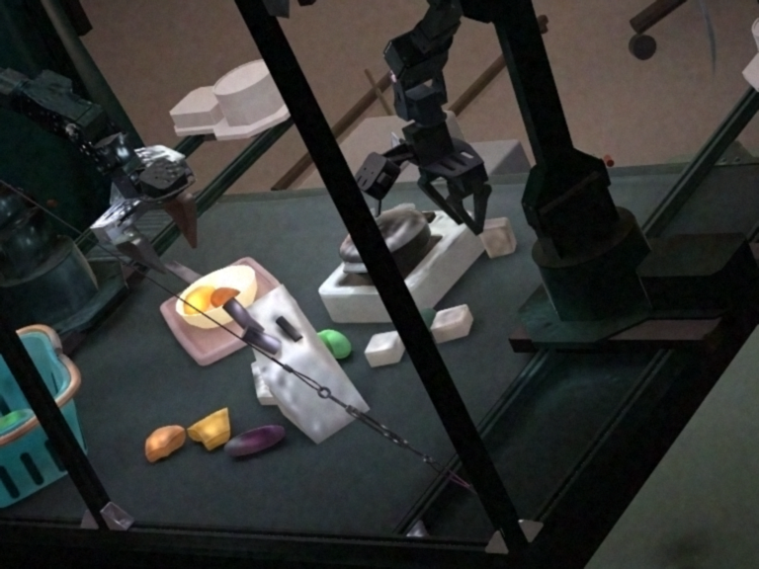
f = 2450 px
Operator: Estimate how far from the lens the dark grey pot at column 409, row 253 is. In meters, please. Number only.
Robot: 3.00
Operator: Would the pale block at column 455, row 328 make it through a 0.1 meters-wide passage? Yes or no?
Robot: yes
